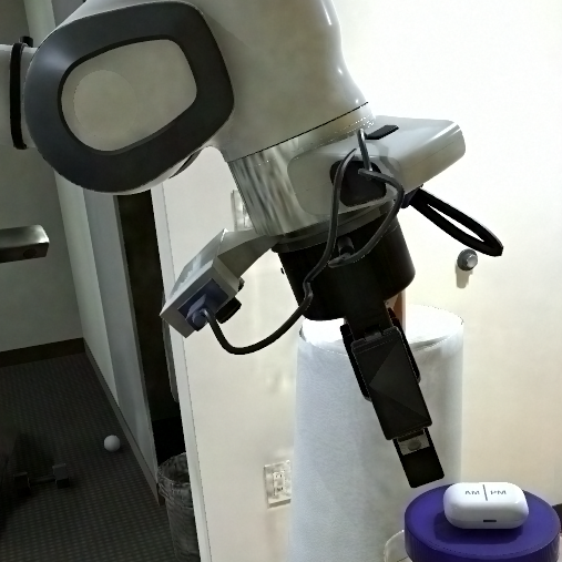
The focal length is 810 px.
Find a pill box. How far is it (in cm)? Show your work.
Pixel: (479, 512)
Opposite edges: (443, 505), (527, 505)
Size in pixels = 527 - 443 = 84 px
Physical size: about 5.9 cm
Distance from the camera = focal length * physical size / size in pixels = 810 * 5.9 / 84 = 56.9 cm
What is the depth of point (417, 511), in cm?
62.5
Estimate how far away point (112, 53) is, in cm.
40.3
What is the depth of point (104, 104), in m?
0.41
